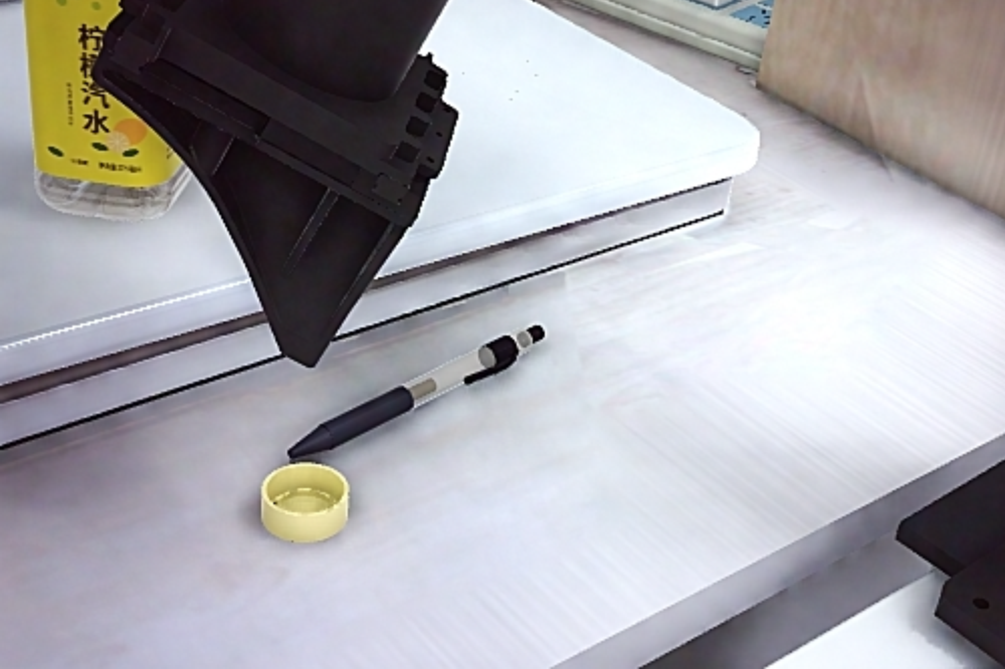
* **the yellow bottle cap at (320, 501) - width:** 0.030 meters
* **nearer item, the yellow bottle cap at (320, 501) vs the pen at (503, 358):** the yellow bottle cap
